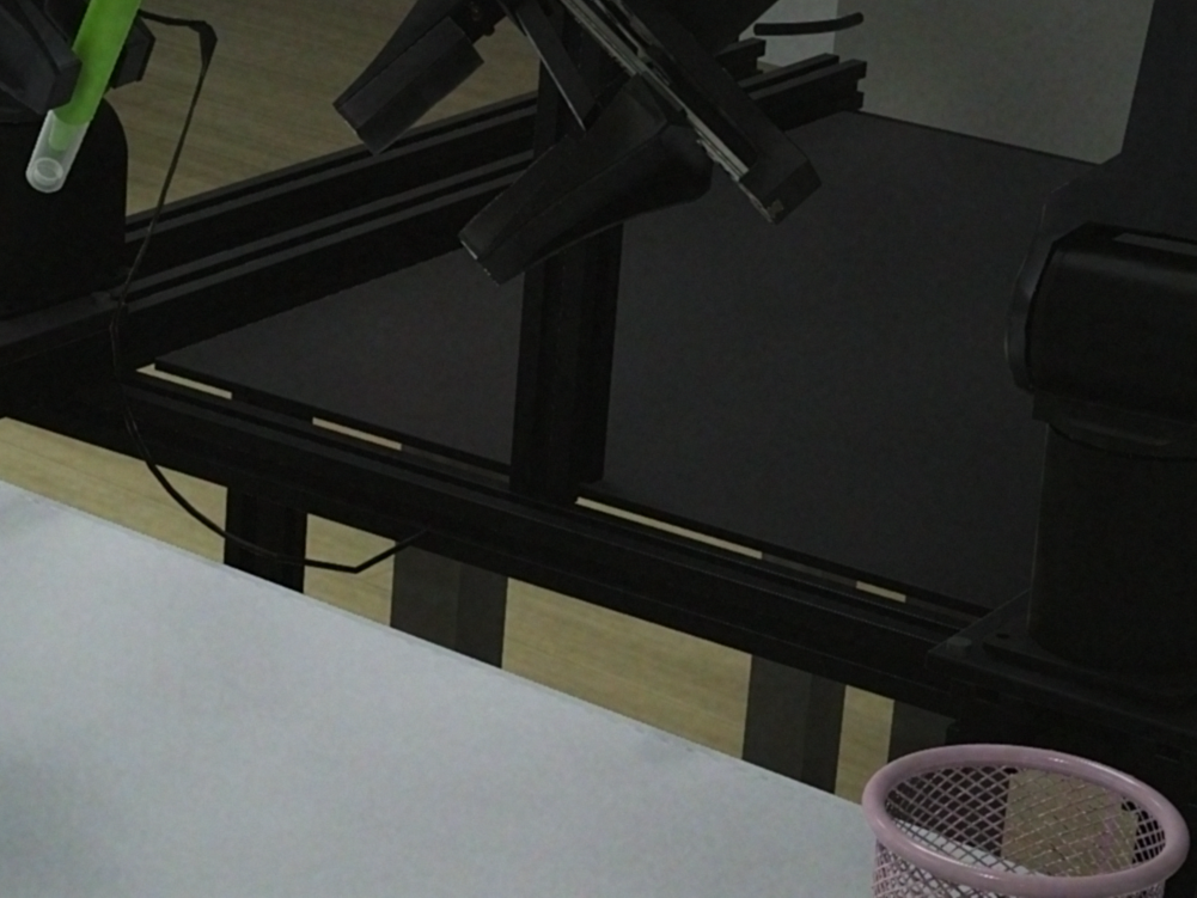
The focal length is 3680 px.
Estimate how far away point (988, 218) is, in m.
2.040
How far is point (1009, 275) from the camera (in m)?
1.937
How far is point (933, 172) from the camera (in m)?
2.123
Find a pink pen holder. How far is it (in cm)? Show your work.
Location: (977, 884)
Edge pixels: (865, 821), (1184, 821)
Apparent size = 1184 − 865 = 319 px
Real size ≈ 8.7 cm
Distance from the camera = focal length × real size / apparent size = 3680 × 8.7 / 319 = 100.4 cm
